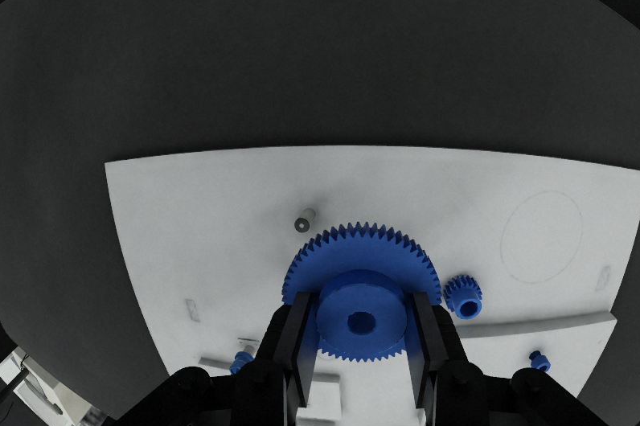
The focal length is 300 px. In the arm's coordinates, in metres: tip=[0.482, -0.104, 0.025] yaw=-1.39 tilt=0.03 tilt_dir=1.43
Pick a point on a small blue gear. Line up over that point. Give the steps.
Small blue gear: at (461, 295)
Where the gripper would land: (366, 246)
Offset right in the picture ~ 0.054 m
Offset up in the picture ~ -0.022 m
Picture right, in the arm's axes = (cos(yaw), sin(yaw)) = (cos(-1.39), sin(-1.39)) = (0.180, -0.984)
Picture up, in the arm's axes = (-sin(yaw), cos(yaw)) = (0.984, 0.180)
Move = offset right * picture right + offset up * picture up = 0.054 * (0.180, -0.984) + (-0.022) * (0.984, 0.180) = (-0.012, -0.057) m
Target = tip + move = (0.482, -0.104) + (-0.012, -0.057) = (0.470, -0.161) m
Distance to move = sqrt((-0.012)**2 + (-0.057)**2) = 0.058 m
Lined up before the move (within 0.02 m)? 0.058 >= 0.02, so no
